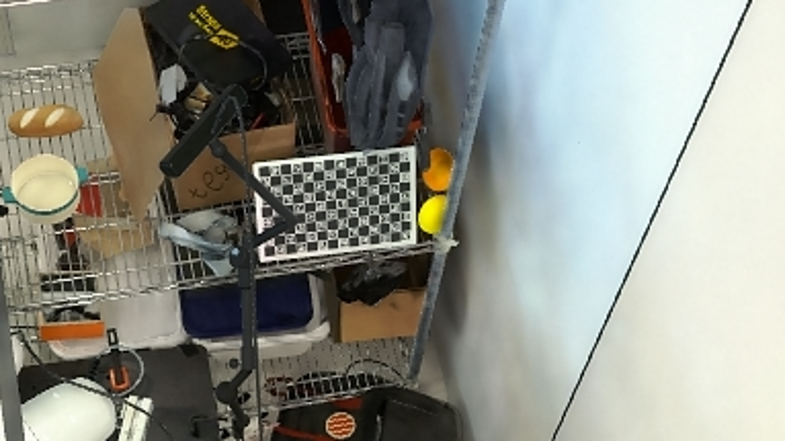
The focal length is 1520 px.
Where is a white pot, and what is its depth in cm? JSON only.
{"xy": [48, 179], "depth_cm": 290.2}
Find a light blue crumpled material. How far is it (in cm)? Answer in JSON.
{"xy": [214, 218], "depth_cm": 287.9}
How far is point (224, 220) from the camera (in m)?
2.887
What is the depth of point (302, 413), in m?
3.423
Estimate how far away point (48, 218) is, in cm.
283.2
